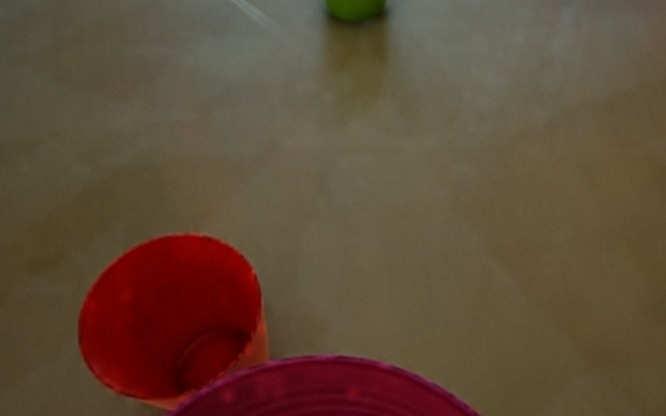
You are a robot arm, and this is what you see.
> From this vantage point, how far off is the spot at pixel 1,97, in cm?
43.8 cm
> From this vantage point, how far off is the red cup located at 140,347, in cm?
26.8 cm
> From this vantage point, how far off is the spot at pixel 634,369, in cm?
28.1 cm
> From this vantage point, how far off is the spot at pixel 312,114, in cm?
40.8 cm
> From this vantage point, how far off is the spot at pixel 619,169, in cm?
36.1 cm
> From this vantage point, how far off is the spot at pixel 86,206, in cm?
37.3 cm
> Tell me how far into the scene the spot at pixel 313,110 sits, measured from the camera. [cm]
41.1 cm
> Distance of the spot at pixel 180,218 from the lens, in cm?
36.2 cm
